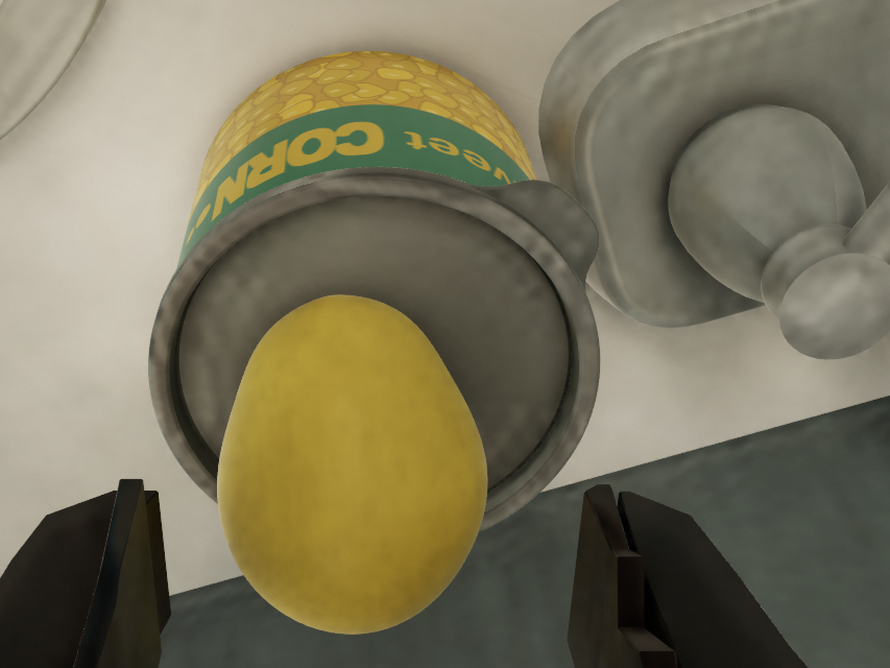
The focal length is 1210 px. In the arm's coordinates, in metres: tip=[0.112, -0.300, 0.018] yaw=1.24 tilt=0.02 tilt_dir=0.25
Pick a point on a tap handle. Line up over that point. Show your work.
Tap handle: at (801, 252)
Spot straight below the gripper: (362, 402)
Gap right in the image ≈ 0.061 m
Gap up in the image ≈ 0.023 m
Image right, in the arm's axes = (cos(yaw), sin(yaw)) = (cos(1.24), sin(1.24)) = (0.325, 0.946)
Image up, in the arm's axes = (-sin(yaw), cos(yaw)) = (-0.946, 0.325)
Move = gap right × image right + gap up × image up = 0.061 × (0.325, 0.946) + 0.023 × (-0.946, 0.325) = (-0.002, 0.065) m
Target = tip + move = (0.112, -0.300) + (-0.002, 0.065) = (0.110, -0.235) m
Length of the move = √((-0.002)² + 0.065²) = 0.065 m
Lined up already (within 0.02 m)? 0.065 ≥ 0.02, so no
